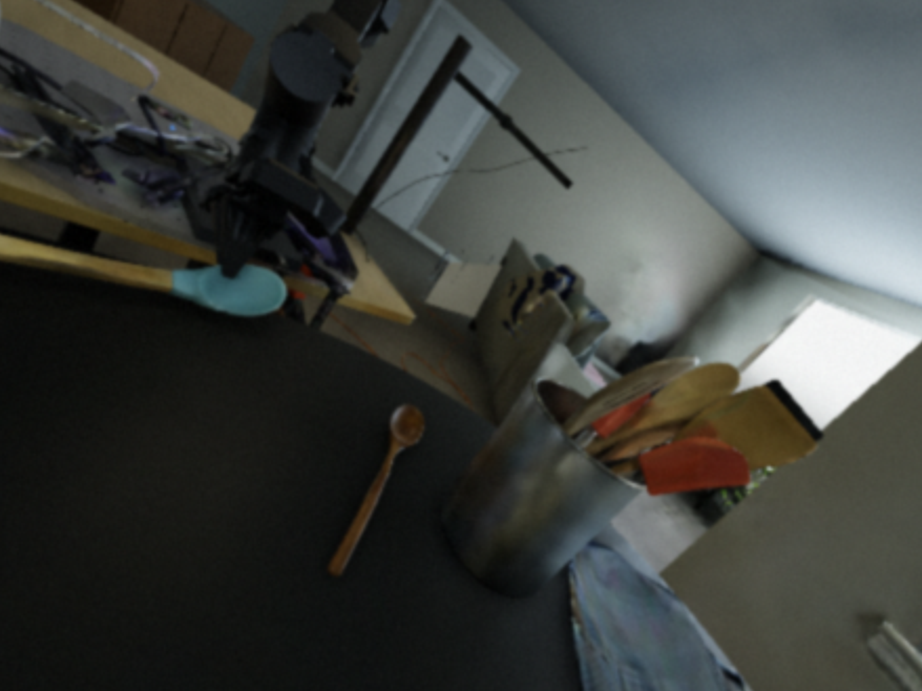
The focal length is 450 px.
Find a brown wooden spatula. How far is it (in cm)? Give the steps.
Position in the image: (763, 442)
Edges: (711, 405), (765, 468)
Size in pixels = sqrt((765 - 711)^2 + (468 - 405)^2) = 83 px
Physical size: about 7.3 cm
Depth = focal length * physical size / size in pixels = 450 * 7.3 / 83 = 39.6 cm
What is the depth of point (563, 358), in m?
2.144
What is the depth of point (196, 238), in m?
0.578
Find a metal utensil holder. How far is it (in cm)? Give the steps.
Position in the image: (492, 515)
Edges: (487, 443), (584, 545)
Size in pixels = sqrt((584 - 487)^2 + (545 - 443)^2) = 141 px
Physical size: about 12.2 cm
Depth = focal length * physical size / size in pixels = 450 * 12.2 / 141 = 38.9 cm
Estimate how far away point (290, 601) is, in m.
0.279
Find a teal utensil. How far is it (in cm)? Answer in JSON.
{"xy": [238, 297], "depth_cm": 44.8}
